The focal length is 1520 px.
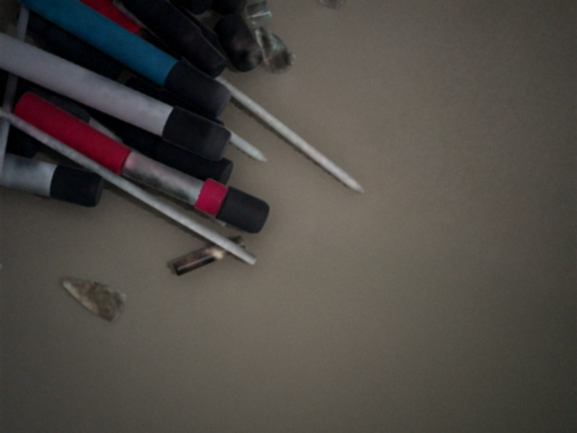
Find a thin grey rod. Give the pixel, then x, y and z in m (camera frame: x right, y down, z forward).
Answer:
(29, 126), at (-0.078, -0.027, 0.454)

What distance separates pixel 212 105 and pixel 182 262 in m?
0.050

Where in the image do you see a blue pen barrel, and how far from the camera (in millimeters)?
(183, 85), 463 millimeters

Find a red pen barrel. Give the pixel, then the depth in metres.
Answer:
[98, 143], 0.453 metres

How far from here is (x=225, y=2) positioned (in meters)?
0.488

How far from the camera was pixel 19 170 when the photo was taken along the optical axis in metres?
0.451

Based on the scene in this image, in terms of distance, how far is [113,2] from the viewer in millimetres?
486

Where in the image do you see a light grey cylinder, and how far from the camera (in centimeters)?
(55,177), 45.0 centimeters

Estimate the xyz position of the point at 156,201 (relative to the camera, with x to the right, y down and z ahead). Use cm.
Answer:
(-3.9, -0.4, 45.2)

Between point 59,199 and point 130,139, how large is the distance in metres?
0.030

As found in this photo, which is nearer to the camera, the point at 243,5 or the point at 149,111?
the point at 149,111

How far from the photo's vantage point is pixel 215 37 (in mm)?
484

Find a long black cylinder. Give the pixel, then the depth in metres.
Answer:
(161,26), 0.472 metres

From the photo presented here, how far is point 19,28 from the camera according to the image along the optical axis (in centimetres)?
47.5

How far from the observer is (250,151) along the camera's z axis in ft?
1.545

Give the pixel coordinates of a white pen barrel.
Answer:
(55,77)

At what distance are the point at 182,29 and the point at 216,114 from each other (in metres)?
0.029

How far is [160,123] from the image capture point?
45.4cm

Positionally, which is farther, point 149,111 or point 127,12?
point 127,12

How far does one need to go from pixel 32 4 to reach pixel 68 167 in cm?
5.8

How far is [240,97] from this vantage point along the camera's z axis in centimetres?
47.6

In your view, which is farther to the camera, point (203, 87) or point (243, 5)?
point (243, 5)

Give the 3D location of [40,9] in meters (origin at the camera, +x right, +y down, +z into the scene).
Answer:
(-0.077, -0.065, 0.473)
